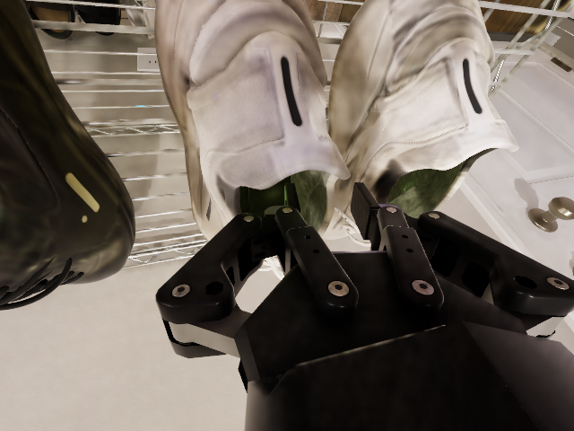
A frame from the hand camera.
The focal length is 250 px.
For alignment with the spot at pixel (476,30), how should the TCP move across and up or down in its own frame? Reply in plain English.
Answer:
It's 78 mm right and 92 mm up in the gripper's frame.
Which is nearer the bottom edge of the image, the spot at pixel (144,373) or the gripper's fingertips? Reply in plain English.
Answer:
The spot at pixel (144,373) is closer to the bottom edge than the gripper's fingertips.
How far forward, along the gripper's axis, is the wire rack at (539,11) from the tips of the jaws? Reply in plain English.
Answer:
97 mm ahead.
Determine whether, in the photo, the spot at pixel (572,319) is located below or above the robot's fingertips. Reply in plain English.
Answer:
The spot at pixel (572,319) appears below the robot's fingertips in the photo.
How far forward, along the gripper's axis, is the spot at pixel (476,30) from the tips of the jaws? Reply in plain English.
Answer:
8 mm ahead.
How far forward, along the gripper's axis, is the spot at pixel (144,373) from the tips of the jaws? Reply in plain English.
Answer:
26 mm ahead.
